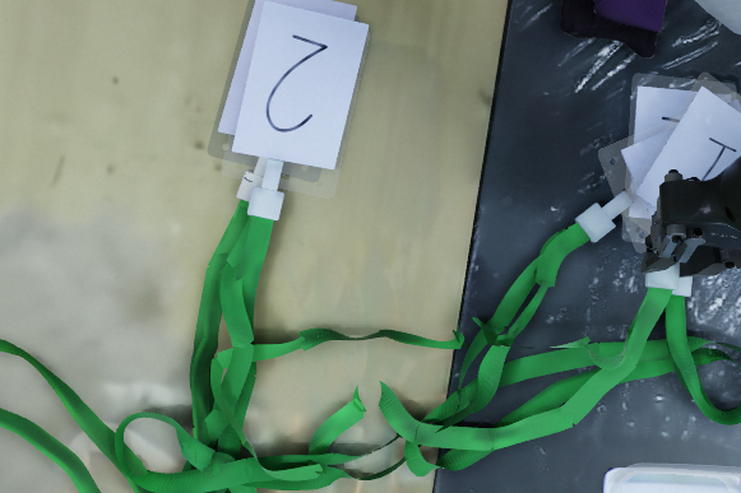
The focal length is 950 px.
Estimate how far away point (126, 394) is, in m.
0.615
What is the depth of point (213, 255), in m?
0.625
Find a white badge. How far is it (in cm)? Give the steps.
Location: (308, 135)
Edge pixels: (269, 218), (316, 12)
Size in pixels = sqrt((316 - 269)^2 + (218 - 12)^2) = 211 px
Actual size: about 14.3 cm
Depth = focal length * actual size / size in pixels = 950 * 14.3 / 211 = 64.4 cm
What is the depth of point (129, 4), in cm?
63.3
